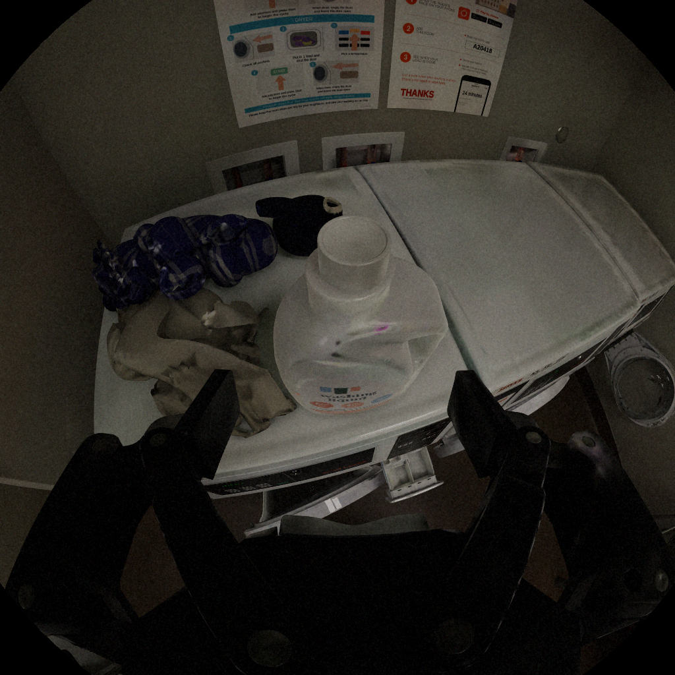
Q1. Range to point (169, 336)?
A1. 14.7 inches.

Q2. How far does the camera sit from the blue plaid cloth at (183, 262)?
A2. The depth is 15.0 inches.

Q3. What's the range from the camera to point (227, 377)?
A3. I'd estimate 3.9 inches.

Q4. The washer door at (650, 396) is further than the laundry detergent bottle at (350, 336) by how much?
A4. Close to 24.8 inches.

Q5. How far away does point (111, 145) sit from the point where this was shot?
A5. The depth is 19.1 inches.

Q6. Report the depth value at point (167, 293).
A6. Estimated at 14.9 inches.

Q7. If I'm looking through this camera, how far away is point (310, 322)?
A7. I'd estimate 8.7 inches.

